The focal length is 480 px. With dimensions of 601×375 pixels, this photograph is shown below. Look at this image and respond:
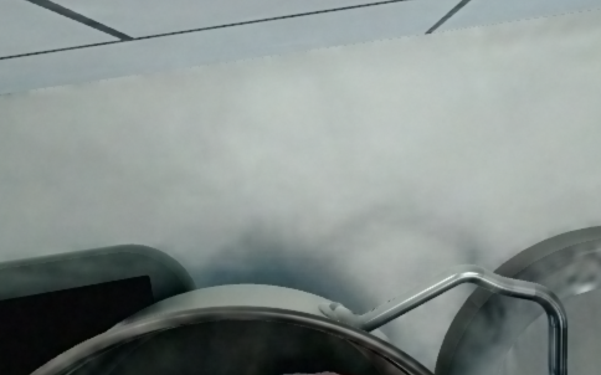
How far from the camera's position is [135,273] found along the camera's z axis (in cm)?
10.6

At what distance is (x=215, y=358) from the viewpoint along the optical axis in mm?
106

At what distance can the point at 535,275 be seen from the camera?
0.329ft

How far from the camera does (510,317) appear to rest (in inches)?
3.99

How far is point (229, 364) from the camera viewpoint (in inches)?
4.18

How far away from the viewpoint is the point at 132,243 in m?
0.110
